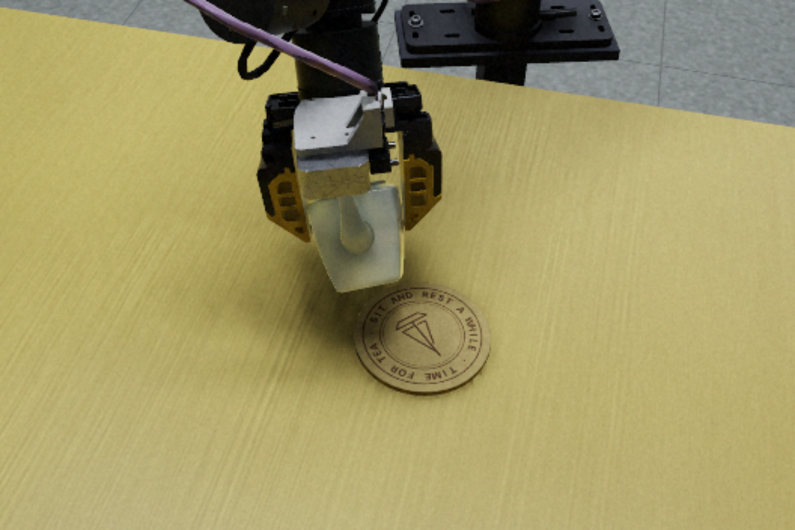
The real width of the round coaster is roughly 9.6 cm.
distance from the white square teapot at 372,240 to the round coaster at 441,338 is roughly 9.7 cm
